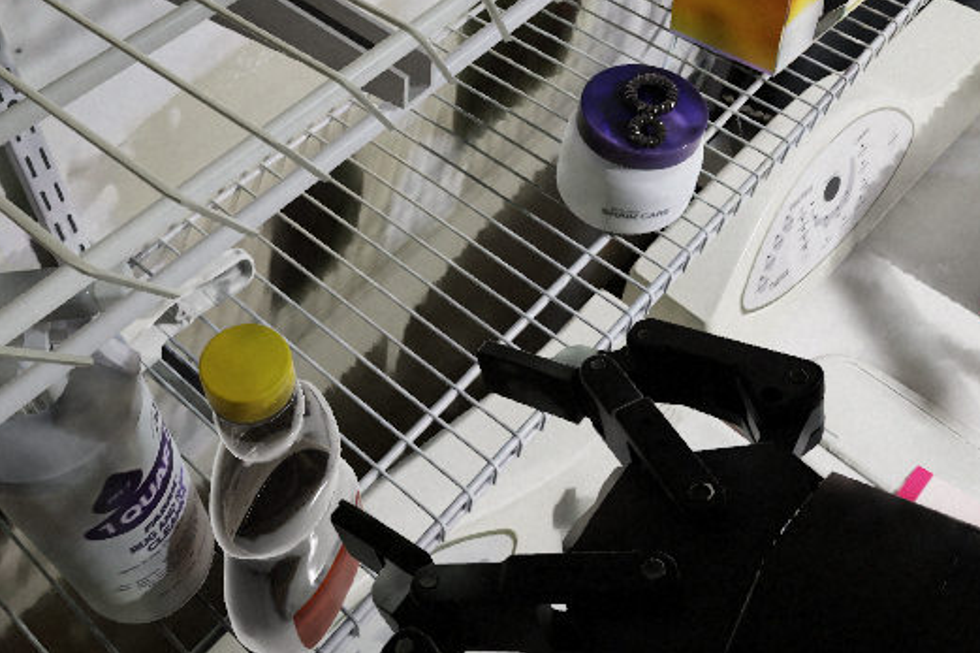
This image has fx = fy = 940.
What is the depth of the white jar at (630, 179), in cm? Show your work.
Real span ≈ 9.8 cm
Edges: (556, 164), (691, 192)
Span in pixels = √((691 − 556)² + (192 − 164)²) = 138 px
Distance = focal length × real span / span in pixels = 940 × 9.8 / 138 = 66.8 cm
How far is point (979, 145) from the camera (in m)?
1.187
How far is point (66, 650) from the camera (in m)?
1.015
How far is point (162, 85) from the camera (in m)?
0.653
